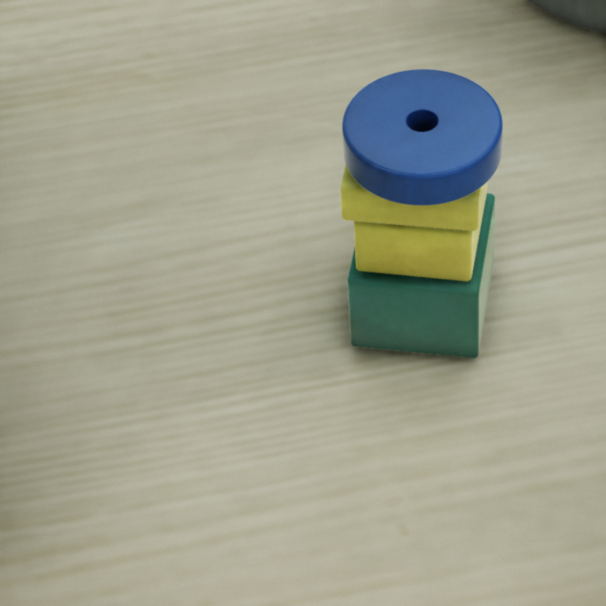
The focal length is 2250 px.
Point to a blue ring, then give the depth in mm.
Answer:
(417, 158), 510 mm

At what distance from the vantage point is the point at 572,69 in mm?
624

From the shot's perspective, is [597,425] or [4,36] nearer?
[597,425]

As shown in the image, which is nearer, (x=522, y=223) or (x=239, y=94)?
(x=522, y=223)

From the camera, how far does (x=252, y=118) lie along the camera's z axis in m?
0.617

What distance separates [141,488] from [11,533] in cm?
3.2

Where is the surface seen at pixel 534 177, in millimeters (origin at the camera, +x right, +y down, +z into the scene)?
(61, -33, 596)

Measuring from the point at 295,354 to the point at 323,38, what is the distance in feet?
0.397

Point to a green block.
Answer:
[405,298]

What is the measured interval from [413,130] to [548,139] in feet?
0.320

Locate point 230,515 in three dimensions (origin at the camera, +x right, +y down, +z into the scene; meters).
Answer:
(-0.017, 0.049, 0.523)

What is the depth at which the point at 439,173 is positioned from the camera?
50.7 cm

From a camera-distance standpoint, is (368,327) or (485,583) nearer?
(485,583)

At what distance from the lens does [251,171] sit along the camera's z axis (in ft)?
1.977

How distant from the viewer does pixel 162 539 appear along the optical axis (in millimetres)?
519

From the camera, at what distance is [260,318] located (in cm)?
56.5

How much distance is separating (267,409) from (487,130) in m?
0.088

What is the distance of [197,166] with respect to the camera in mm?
605

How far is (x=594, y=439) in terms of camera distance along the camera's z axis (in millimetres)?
533
